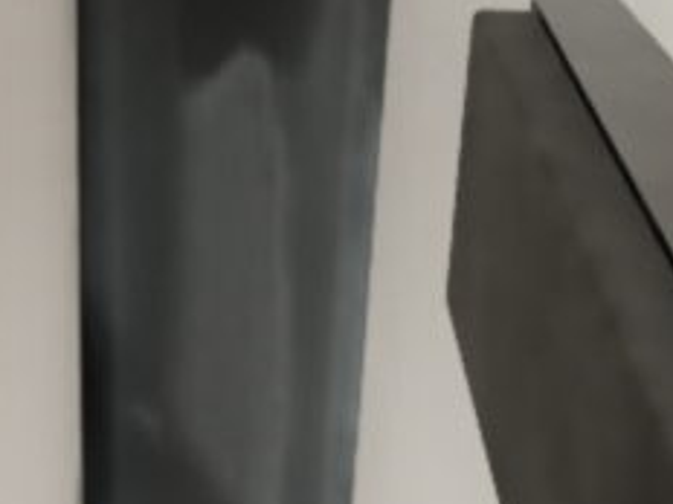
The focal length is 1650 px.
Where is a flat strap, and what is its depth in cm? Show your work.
Location: (187, 102)
Opposite edges: (79, 211), (376, 211)
Span in pixels = 376 - 79 = 297 px
True span ≈ 2.1 cm
Depth = focal length × true span / span in pixels = 1650 × 2.1 / 297 = 11.7 cm
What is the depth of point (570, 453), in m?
0.061
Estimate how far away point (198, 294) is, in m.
0.118
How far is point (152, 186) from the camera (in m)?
0.115
